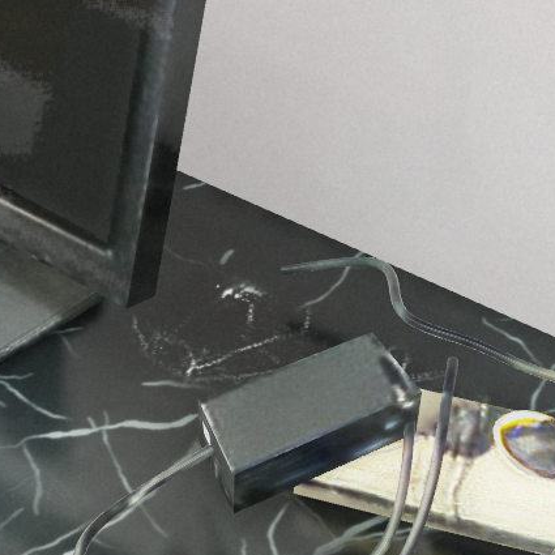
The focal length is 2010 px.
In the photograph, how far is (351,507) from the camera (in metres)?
1.007

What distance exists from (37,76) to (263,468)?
0.215 metres

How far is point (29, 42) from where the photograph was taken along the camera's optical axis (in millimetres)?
958

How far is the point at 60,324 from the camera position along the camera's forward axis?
43.61 inches

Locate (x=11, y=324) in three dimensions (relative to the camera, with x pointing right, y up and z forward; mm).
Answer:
(-145, -26, 1098)

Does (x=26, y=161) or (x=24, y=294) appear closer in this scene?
(x=26, y=161)

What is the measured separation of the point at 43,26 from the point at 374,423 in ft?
0.806

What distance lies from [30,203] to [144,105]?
0.096 metres

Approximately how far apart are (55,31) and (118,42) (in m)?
0.038

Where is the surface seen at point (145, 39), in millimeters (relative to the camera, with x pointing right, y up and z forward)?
(-60, 108, 916)

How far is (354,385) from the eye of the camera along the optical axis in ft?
3.208

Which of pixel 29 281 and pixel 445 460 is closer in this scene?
pixel 445 460

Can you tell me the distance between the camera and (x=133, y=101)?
0.931m

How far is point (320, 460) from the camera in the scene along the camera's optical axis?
0.973 metres

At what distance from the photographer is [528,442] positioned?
975 mm

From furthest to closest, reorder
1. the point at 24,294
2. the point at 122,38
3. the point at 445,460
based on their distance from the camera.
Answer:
1. the point at 24,294
2. the point at 445,460
3. the point at 122,38

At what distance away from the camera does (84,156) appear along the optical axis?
37.76 inches
